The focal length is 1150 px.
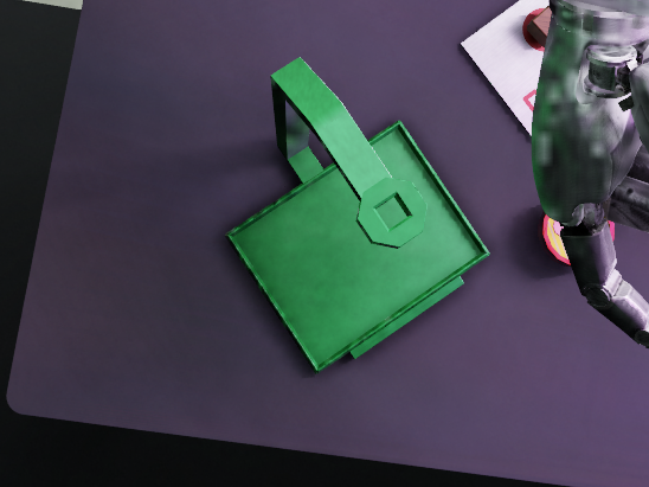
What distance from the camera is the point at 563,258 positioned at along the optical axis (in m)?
0.719

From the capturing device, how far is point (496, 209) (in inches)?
29.40

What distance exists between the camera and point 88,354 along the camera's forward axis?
2.409 feet

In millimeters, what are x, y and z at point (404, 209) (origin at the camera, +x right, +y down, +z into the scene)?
(34, -15, 487)

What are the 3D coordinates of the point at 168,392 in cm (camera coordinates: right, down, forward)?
(-9.5, 9.1, 73.4)

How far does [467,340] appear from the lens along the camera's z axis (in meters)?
0.741

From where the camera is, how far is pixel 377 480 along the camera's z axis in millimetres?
1486

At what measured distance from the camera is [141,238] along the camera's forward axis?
73.9cm

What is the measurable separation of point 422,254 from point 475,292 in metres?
0.042

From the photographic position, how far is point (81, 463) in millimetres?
1478

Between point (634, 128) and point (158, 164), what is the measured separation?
13.07 inches

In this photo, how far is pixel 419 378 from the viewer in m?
0.739

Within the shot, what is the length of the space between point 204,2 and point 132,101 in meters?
0.079
